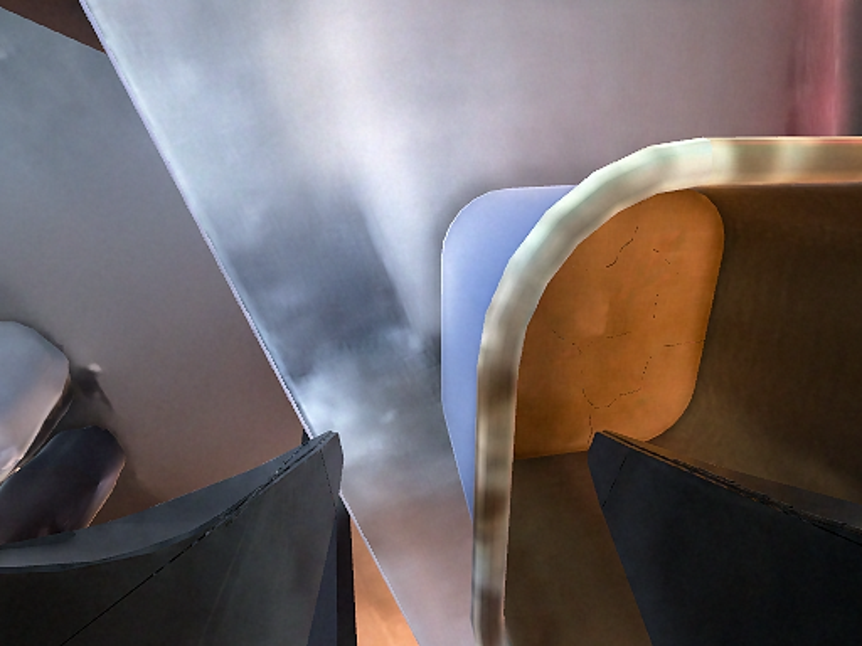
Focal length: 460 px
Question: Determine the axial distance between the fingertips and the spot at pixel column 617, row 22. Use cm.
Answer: 11.7 centimetres

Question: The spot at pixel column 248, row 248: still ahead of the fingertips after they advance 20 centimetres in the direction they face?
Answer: nope

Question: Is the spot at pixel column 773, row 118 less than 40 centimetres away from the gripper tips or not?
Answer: yep

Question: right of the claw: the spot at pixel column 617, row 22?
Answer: yep

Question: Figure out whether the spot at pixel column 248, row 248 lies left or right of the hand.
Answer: left

